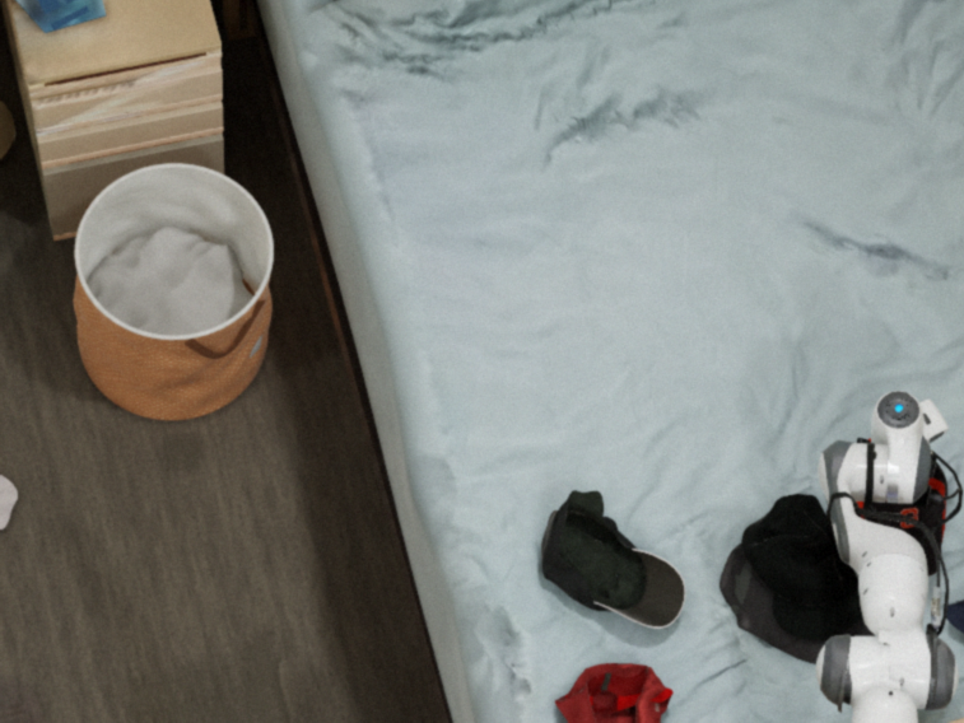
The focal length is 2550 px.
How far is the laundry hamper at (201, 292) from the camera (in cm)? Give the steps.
Actual span ~ 38.2 cm
Endpoints: (75, 289), (271, 294)
Span in the image = sqrt((271 - 75)**2 + (294 - 289)**2) = 196 px
Depth = focal length * actual span / span in the image = 2550 * 38.2 / 196 = 497.0 cm
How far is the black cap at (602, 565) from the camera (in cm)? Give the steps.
Actual span ~ 27.6 cm
Endpoints: (551, 514), (664, 627)
Span in the image = sqrt((664 - 551)**2 + (627 - 514)**2) = 160 px
Depth = focal length * actual span / span in the image = 2550 * 27.6 / 160 = 439.9 cm
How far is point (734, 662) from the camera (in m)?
4.43
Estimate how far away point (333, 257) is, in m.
5.08
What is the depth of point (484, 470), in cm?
451.9
